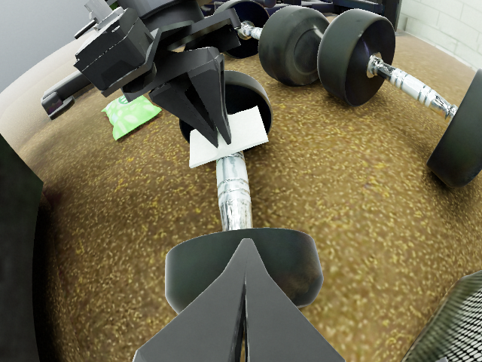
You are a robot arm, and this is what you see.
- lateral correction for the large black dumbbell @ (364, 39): right
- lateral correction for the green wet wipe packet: left
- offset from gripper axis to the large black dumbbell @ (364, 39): 155 mm to the right, 142 mm up
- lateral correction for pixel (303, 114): right
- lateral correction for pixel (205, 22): left
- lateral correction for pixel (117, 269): left
